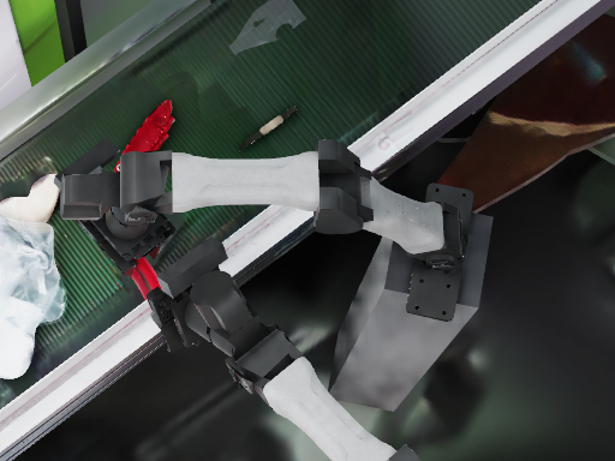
Please identify which of the flat grey translucent scrap at [279, 15] and the surface at [601, 91] is nearest the camera. Answer: flat grey translucent scrap at [279, 15]
Please identify which of the surface at [107, 243] and the surface at [565, 130] is nearest the camera. Answer: surface at [107, 243]
Please identify which of the surface at [467, 215] and the surface at [559, 106] is nearest the camera. Answer: surface at [467, 215]
I want to know how far the surface at [83, 389] is from the camera. (in feet) Digits only. Answer: 7.7
How far off is the surface at [163, 114] from whoever took this picture? (in feet) Digits only. Answer: 7.9
What's the straight distance from the surface at [467, 215] over to the flat grey translucent scrap at [279, 15]? (in feet) Digits only. Answer: 1.3
Can you estimate how far the surface at [559, 106] is from the surface at [107, 243]? (in feet) Digits only. Answer: 3.7
